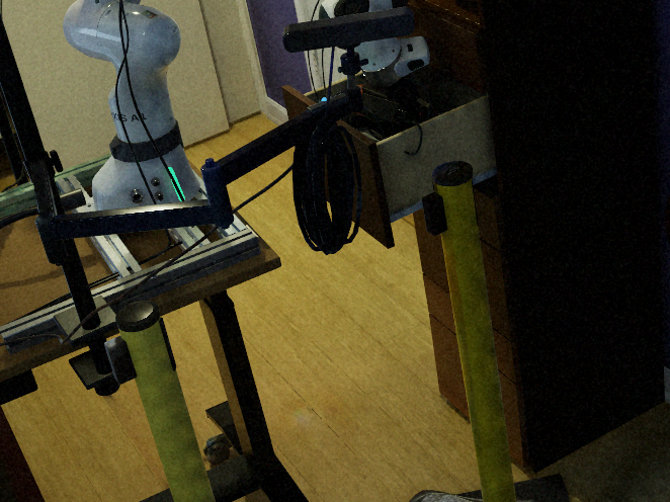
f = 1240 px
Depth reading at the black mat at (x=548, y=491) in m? 2.76
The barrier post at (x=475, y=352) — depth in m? 2.13
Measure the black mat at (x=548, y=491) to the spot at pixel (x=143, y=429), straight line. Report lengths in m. 1.07
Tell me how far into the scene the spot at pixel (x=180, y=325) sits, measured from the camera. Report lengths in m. 3.57
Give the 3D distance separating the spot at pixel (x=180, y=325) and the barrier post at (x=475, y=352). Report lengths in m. 1.60
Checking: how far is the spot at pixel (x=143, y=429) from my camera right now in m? 3.21
